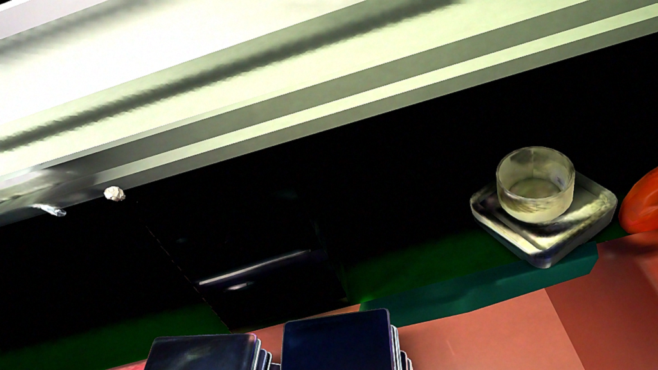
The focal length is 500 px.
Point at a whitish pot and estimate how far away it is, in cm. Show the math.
Position in the image: (569, 214)
Endpoints: (496, 169), (586, 242)
Apparent size = √((586 − 496)² + (242 − 169)²) = 116 px
Real size ≈ 17.9 cm
Depth = focal length × real size ÷ apparent size = 500 × 17.9 ÷ 116 = 77.2 cm
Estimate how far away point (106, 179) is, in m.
0.600
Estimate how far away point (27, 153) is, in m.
0.640
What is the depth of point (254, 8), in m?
0.726
